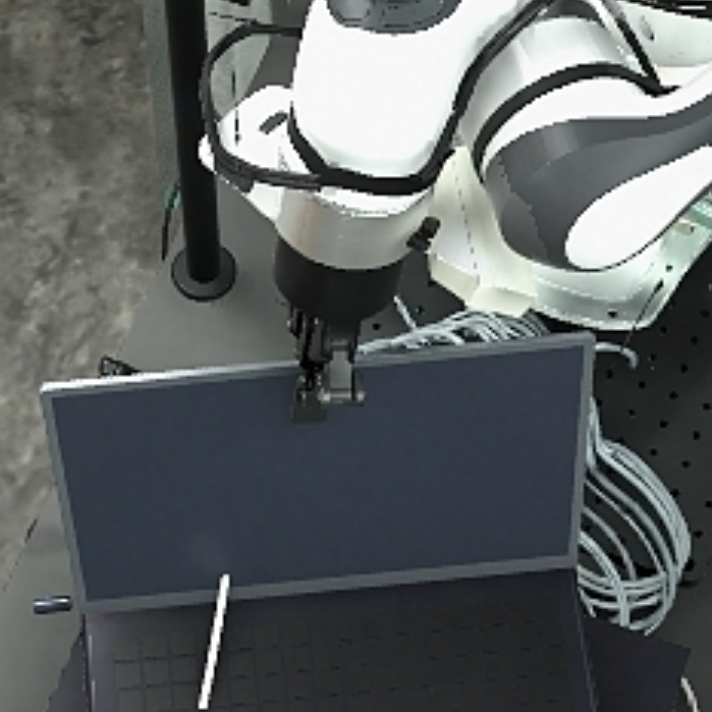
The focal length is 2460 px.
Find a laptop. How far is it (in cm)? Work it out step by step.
Pixel: (368, 698)
Endpoints: (82, 662), (583, 614)
Apparent size = sqrt((583 - 82)^2 + (662 - 614)^2) = 503 px
Physical size ≈ 33.9 cm
Depth = focal length * physical size / apparent size = 2460 * 33.9 / 503 = 165.8 cm
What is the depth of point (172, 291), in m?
1.936
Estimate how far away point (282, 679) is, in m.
1.647
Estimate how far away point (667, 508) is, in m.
1.801
